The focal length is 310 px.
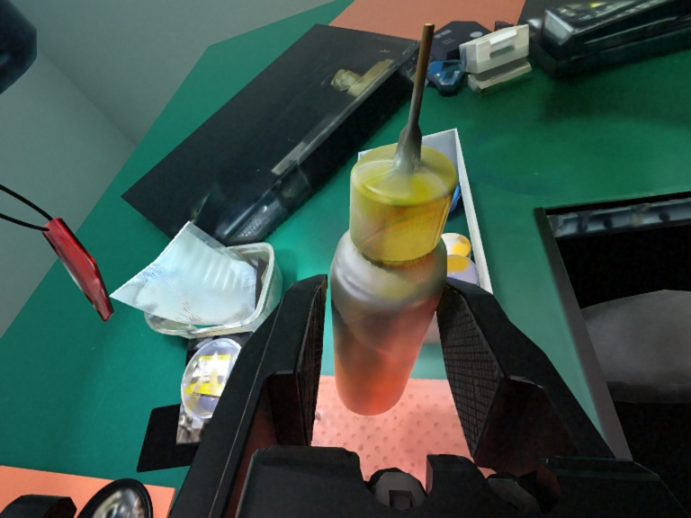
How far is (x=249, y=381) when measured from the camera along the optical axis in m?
0.061

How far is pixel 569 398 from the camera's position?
57mm

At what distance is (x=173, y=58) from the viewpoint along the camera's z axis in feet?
5.038

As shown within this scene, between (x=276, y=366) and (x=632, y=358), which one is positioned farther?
(x=632, y=358)

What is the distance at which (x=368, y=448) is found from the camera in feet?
0.660

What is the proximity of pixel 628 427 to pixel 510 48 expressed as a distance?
87.6 cm

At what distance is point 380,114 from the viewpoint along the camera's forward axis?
0.384m

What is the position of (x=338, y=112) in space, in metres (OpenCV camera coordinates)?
(-0.008, -0.168, 0.359)

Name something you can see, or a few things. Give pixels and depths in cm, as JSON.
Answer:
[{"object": "white paper", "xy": [196, 281], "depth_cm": 23.5}, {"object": "bottle", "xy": [369, 279], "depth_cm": 7.6}, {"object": "cream box", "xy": [472, 58], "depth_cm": 36.0}]

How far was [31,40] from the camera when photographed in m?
0.093

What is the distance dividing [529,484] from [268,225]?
0.329 metres

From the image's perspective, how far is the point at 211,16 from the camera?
1375 mm

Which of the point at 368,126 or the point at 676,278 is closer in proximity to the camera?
the point at 368,126

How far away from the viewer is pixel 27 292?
142.3 centimetres

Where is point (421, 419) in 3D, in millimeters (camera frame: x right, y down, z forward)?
(49, 104, 201)

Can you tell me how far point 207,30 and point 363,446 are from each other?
1804mm

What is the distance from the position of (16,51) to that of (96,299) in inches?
3.16
